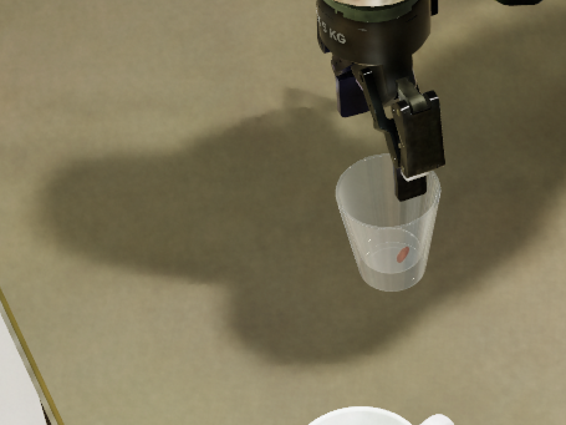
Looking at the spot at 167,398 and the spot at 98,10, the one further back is the spot at 98,10.
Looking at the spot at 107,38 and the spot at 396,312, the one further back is the spot at 107,38.
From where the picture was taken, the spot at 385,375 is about 1.44 metres away.
